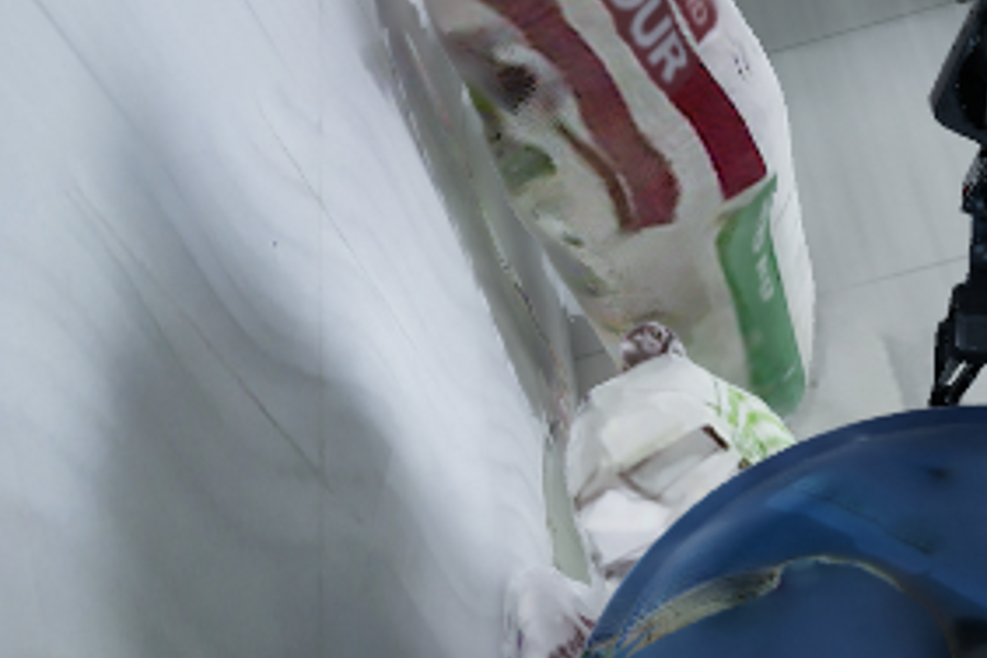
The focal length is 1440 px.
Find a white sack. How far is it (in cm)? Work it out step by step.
Position in the image: (680, 166)
Endpoints: (501, 177), (765, 59)
Size in the image = sqrt((765 - 501)**2 + (177 - 59)**2) = 289 px
Physical size ~ 31.9 cm
Distance from the camera = focal length * physical size / size in the image = 1440 * 31.9 / 289 = 158.9 cm
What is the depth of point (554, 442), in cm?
176.4
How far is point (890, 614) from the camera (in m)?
0.975
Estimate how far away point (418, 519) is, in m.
1.138
